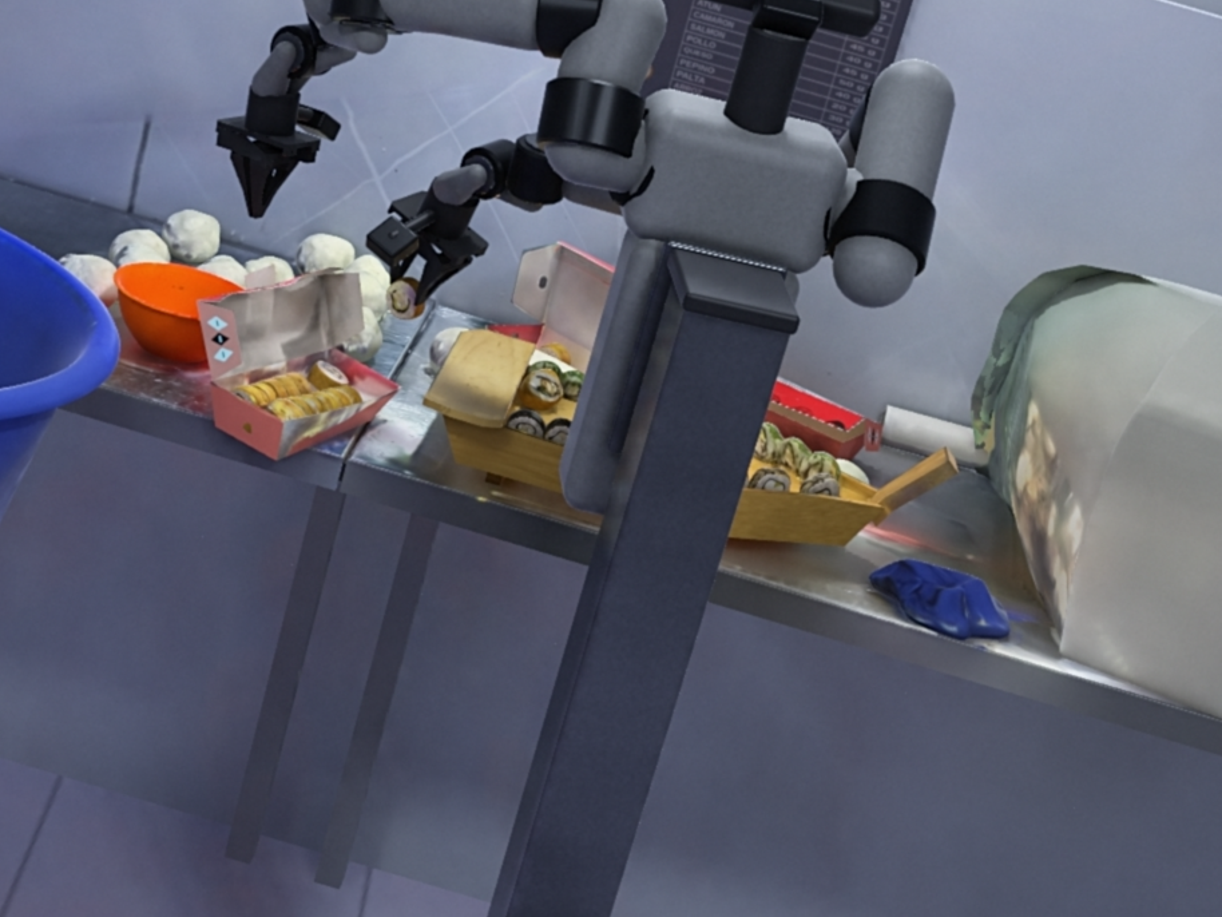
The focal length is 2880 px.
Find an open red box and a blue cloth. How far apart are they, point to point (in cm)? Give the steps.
Open red box: at (245, 334), depth ≈ 312.9 cm
Blue cloth: at (964, 610), depth ≈ 309.1 cm
Difference in the image plane ≈ 83.3 cm
Depth difference = 312.9 − 309.1 = 3.8 cm
Total distance = √(difference in the image plane² + depth difference²) = √(83.3² + 3.8²) = 83.4 cm
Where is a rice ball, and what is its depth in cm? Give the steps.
Pixel: (179, 238)
Edge pixels: (162, 235), (218, 235)
Apparent span = 218 − 162 = 56 px
Physical span ≈ 6.9 cm
Depth = focal length × physical span ÷ apparent span = 2880 × 6.9 ÷ 56 = 354.9 cm
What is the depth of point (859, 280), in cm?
270.7
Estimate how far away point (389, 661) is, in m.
3.73
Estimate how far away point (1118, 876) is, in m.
3.82
